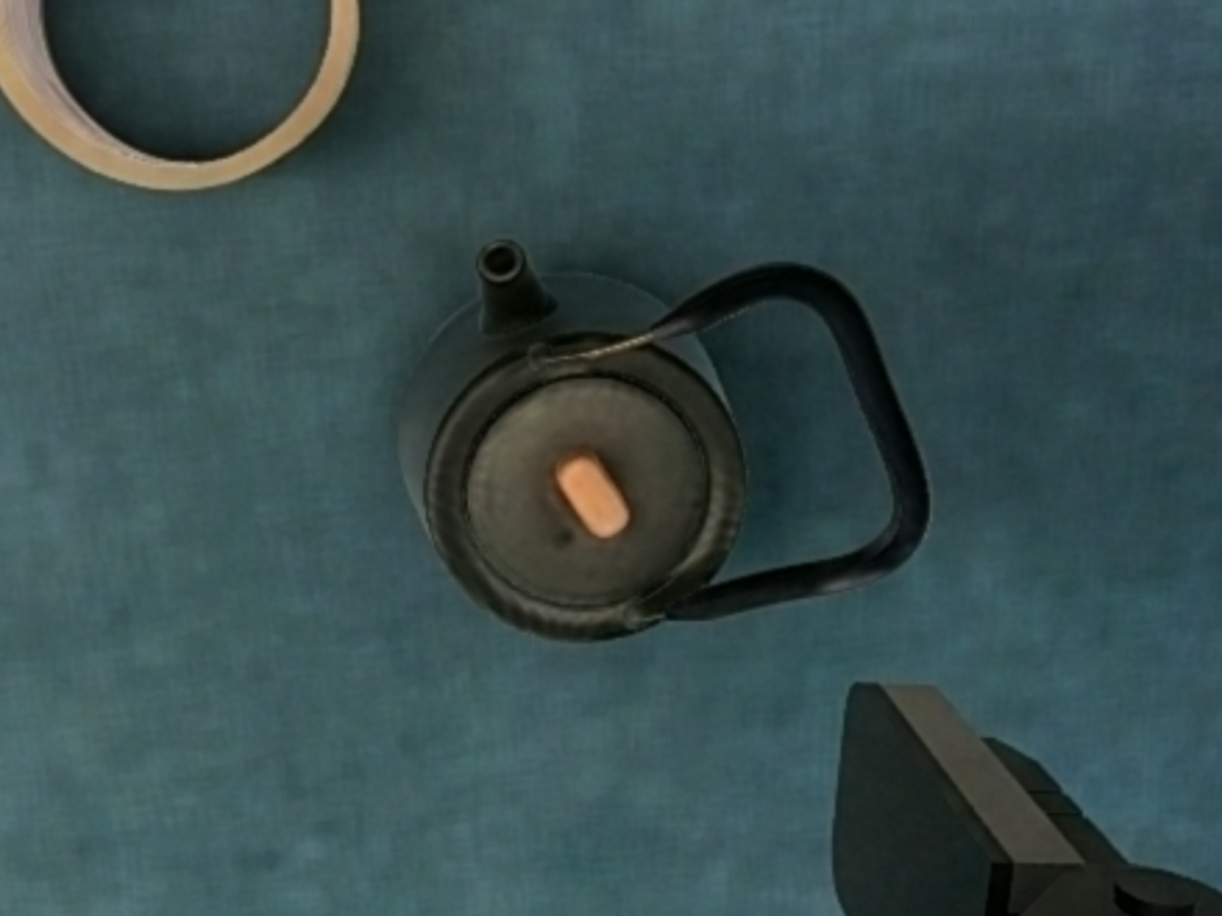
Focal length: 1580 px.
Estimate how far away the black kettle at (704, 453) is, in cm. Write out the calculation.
Physical span ≈ 13.2 cm
Endpoints: (398, 430), (926, 471)
Apparent span = √((926 - 398)² + (471 - 430)²) = 530 px
Distance from the camera = focal length · physical span / apparent span = 1580 · 13.2 / 530 = 39.4 cm
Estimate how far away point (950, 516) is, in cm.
45.5
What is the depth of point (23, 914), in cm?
49.0
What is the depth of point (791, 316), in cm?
44.0
